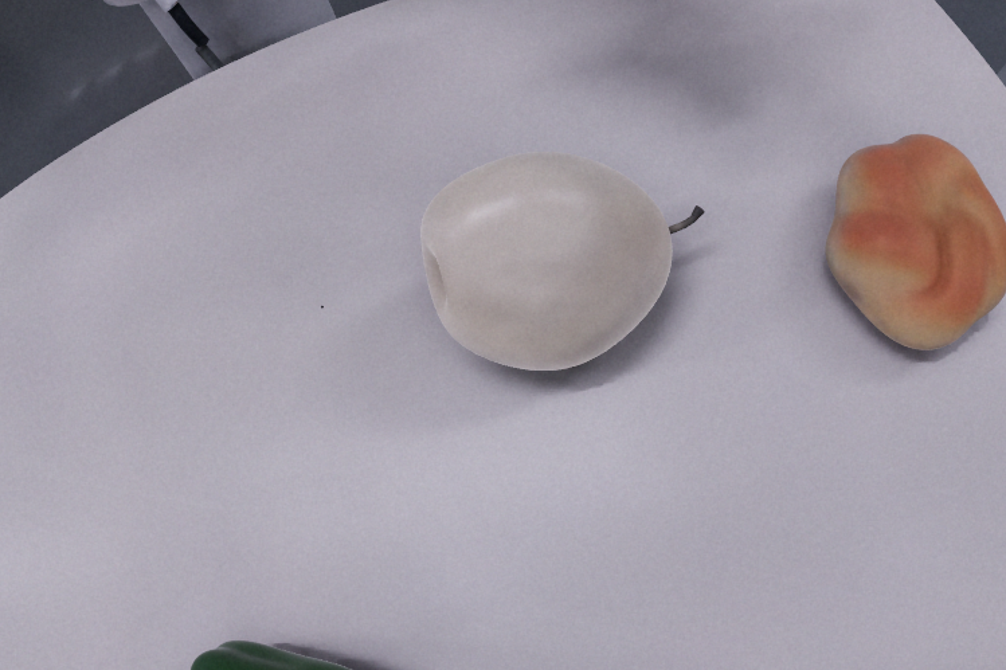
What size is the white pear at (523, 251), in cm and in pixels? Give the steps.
True size ≈ 8.4 cm
Opposite edges: (427, 209), (651, 308)
Size in the image = sqrt((651 - 427)^2 + (308 - 209)^2) = 245 px
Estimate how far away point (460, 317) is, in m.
0.19
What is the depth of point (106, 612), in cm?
20.3
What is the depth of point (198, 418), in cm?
23.4
